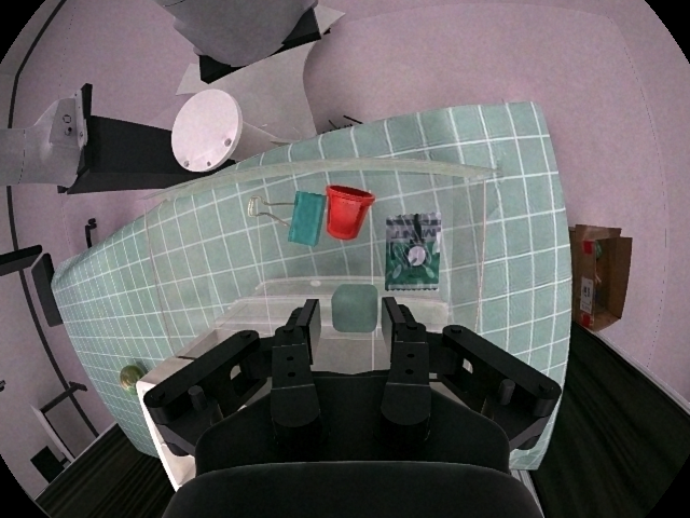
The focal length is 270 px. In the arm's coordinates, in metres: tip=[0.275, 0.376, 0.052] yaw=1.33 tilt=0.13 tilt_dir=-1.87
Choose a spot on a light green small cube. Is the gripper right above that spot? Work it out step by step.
Light green small cube: at (357, 303)
Going straight down, the gripper lands at: (352, 311)
Offset right in the picture ≈ 0.004 m
Offset up in the picture ≈ 0.005 m
Picture right, in the arm's axes = (cos(yaw), sin(yaw)) = (cos(1.33), sin(1.33)) = (0.238, 0.971)
Picture up, in the arm's axes = (-sin(yaw), cos(yaw)) = (-0.971, 0.238)
Move = offset right × picture right + offset up × picture up = 0.004 × (0.238, 0.971) + 0.005 × (-0.971, 0.238) = (-0.004, 0.005) m
New position = tip + move = (0.275, 0.376) + (-0.004, 0.005) = (0.271, 0.381) m
Length of the move = √((-0.004)² + 0.005²) = 0.006 m
Lined up (within 0.02 m)? 0.006 < 0.02, so yes
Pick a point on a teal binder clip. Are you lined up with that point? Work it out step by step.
Teal binder clip: at (304, 234)
Going straight down, the gripper lands at: (352, 311)
Offset right in the picture ≈ -0.031 m
Offset up in the picture ≈ 0.044 m
Picture right, in the arm's axes = (cos(yaw), sin(yaw)) = (cos(1.33), sin(1.33)) = (0.238, 0.971)
Picture up, in the arm's axes = (-sin(yaw), cos(yaw)) = (-0.971, 0.238)
Move = offset right × picture right + offset up × picture up = -0.031 × (0.238, 0.971) + 0.044 × (-0.971, 0.238) = (-0.050, -0.020) m
New position = tip + move = (0.275, 0.376) + (-0.050, -0.020) = (0.225, 0.356) m
Length of the move = √((-0.050)² + (-0.020)²) = 0.054 m
Lined up (within 0.02 m)? 0.054 ≥ 0.02, so no
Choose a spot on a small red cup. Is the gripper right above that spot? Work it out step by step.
Small red cup: at (355, 201)
Going straight down, the gripper lands at: (352, 311)
Offset right in the picture ≈ 0.004 m
Offset up in the picture ≈ 0.065 m
Picture right, in the arm's axes = (cos(yaw), sin(yaw)) = (cos(1.33), sin(1.33)) = (0.238, 0.971)
Picture up, in the arm's axes = (-sin(yaw), cos(yaw)) = (-0.971, 0.238)
Move = offset right × picture right + offset up × picture up = 0.004 × (0.238, 0.971) + 0.065 × (-0.971, 0.238) = (-0.062, 0.019) m
New position = tip + move = (0.275, 0.376) + (-0.062, 0.019) = (0.213, 0.395) m
Length of the move = √((-0.062)² + 0.019²) = 0.065 m
Lined up (within 0.02 m)? 0.065 ≥ 0.02, so no
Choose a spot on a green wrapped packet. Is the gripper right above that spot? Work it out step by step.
Green wrapped packet: at (421, 233)
Going straight down, the gripper lands at: (352, 311)
Offset right in the picture ≈ 0.042 m
Offset up in the picture ≈ 0.043 m
Picture right, in the arm's axes = (cos(yaw), sin(yaw)) = (cos(1.33), sin(1.33)) = (0.238, 0.971)
Picture up, in the arm's axes = (-sin(yaw), cos(yaw)) = (-0.971, 0.238)
Move = offset right × picture right + offset up × picture up = 0.042 × (0.238, 0.971) + 0.043 × (-0.971, 0.238) = (-0.032, 0.051) m
New position = tip + move = (0.275, 0.376) + (-0.032, 0.051) = (0.243, 0.427) m
Length of the move = √((-0.032)² + 0.051²) = 0.060 m
Lined up (within 0.02 m)? 0.060 ≥ 0.02, so no
